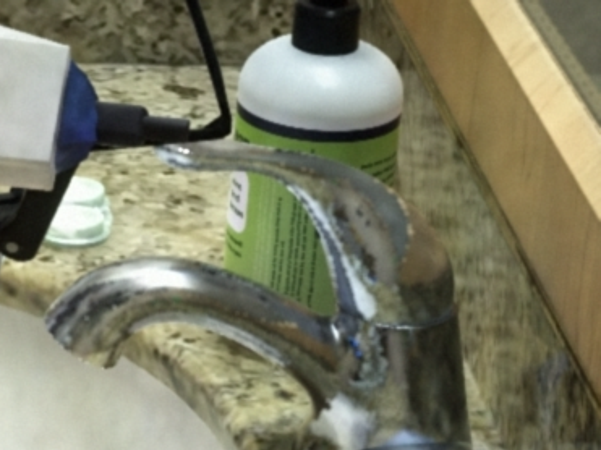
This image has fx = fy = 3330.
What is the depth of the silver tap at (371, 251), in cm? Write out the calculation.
Physical size ≈ 10.5 cm
Endpoints: (236, 140), (447, 313)
Size in the image = sqrt((447 - 236)^2 + (313 - 140)^2) = 273 px
Distance = focal length * physical size / size in the image = 3330 * 10.5 / 273 = 128.1 cm
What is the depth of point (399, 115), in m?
1.347
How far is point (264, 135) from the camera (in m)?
1.338
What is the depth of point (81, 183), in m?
1.524
